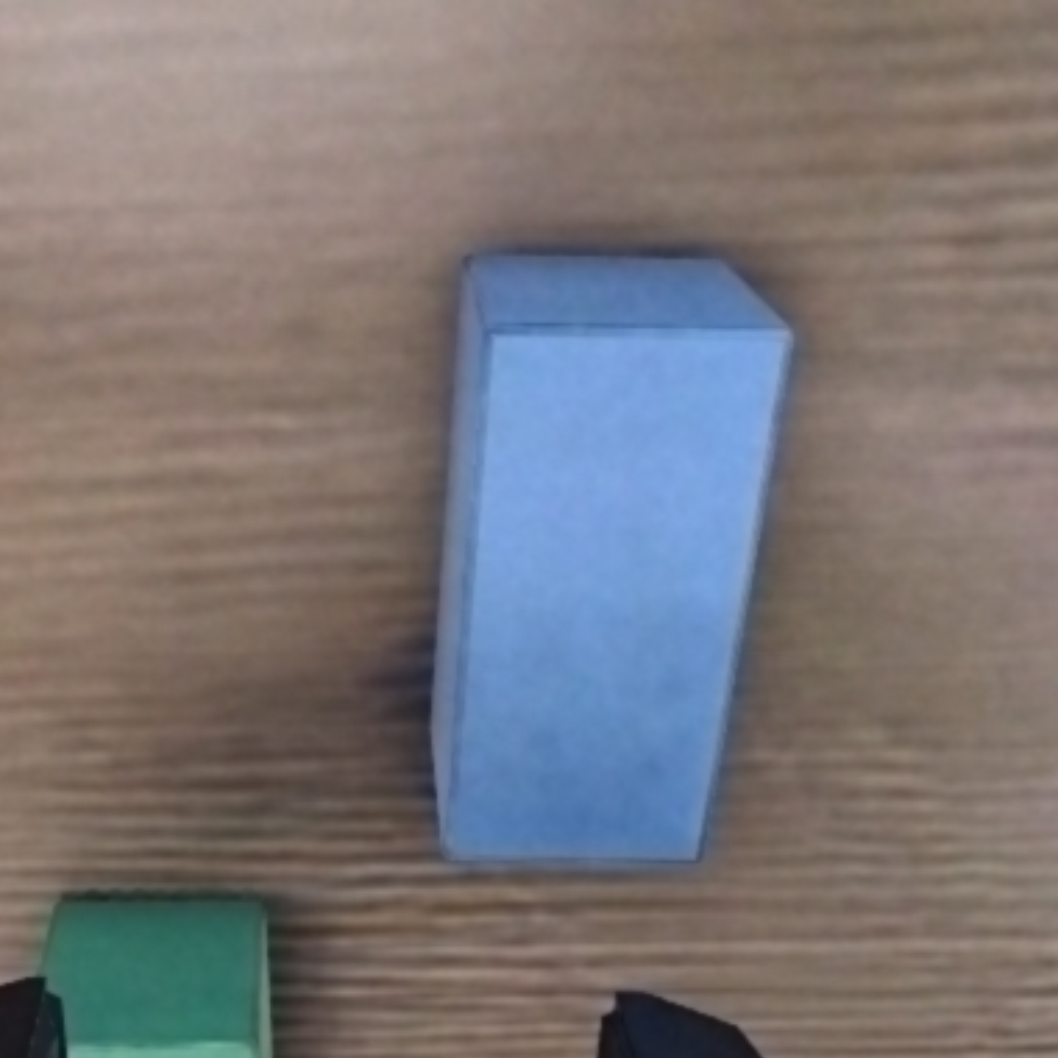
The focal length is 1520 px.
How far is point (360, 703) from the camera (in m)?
0.191
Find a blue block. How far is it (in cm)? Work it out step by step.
Pixel: (558, 547)
Opposite edges: (588, 862), (630, 256)
Apparent size = √((630 − 588)² + (862 − 256)²) = 607 px
Real size ≈ 6.5 cm
Distance = focal length × real size / apparent size = 1520 × 6.5 / 607 = 16.3 cm
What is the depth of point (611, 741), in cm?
15.9
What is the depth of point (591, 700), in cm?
15.7
